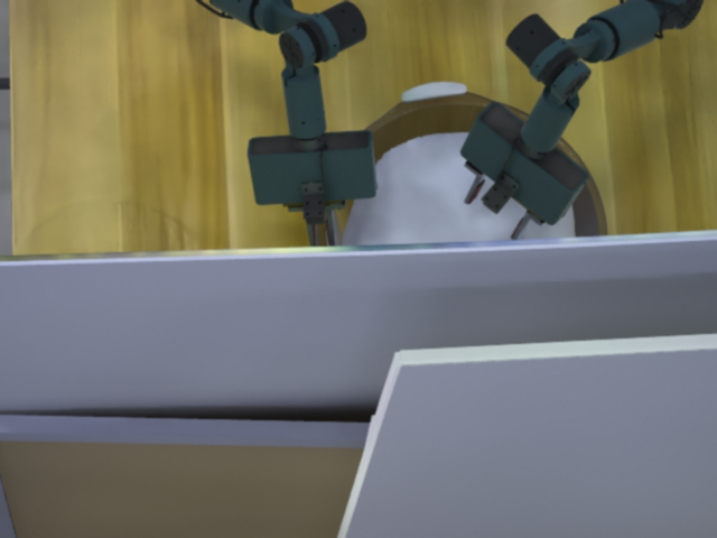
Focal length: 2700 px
Pixel (249,378) is less than 1.3 m from camera, true?
Answer: No
Pixel (682,251) is less than 5 m from camera, true?
Answer: Yes
Pixel (564,266) is less than 4 m from camera, true?
Answer: Yes
Pixel (459,148) is less than 8 m from camera, true?
Answer: Yes
Pixel (512,253) is less than 1 m from camera, true?
Answer: No
Pixel (443,480) is less than 3.1 m from camera, true?
Answer: Yes
What's the distance from my viewpoint to pixel (576,57) (meters)?
Answer: 3.23 m
